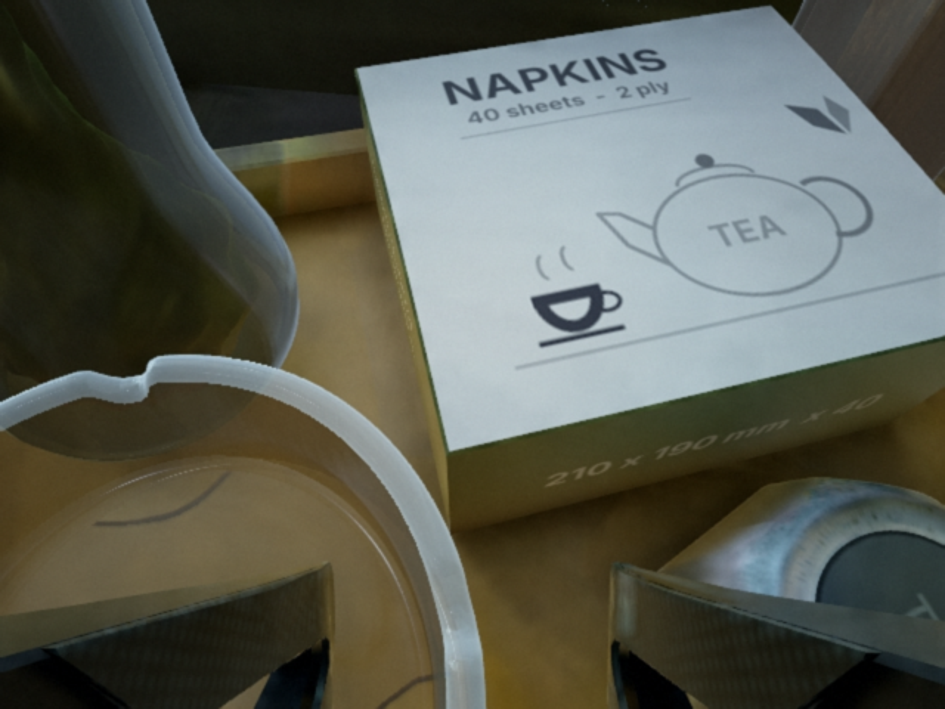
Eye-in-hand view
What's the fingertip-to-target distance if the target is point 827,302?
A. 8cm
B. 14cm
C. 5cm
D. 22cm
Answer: A
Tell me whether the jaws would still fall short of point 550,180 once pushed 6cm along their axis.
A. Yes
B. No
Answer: B
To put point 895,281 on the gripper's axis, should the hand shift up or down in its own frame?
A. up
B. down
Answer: A
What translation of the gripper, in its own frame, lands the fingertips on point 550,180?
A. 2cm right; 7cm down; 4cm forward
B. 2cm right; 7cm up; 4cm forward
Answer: B
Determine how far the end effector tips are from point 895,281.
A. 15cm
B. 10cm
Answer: B
